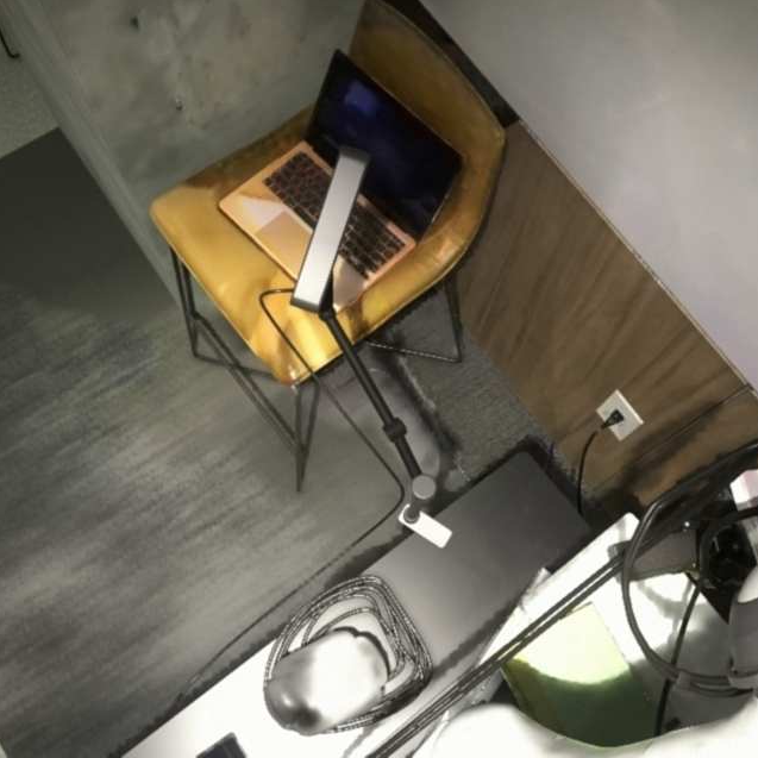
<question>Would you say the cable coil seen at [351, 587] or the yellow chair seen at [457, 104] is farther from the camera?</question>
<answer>the yellow chair</answer>
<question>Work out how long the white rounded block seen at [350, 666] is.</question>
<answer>~153 mm</answer>
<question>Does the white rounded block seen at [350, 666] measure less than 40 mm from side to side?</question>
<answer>no</answer>
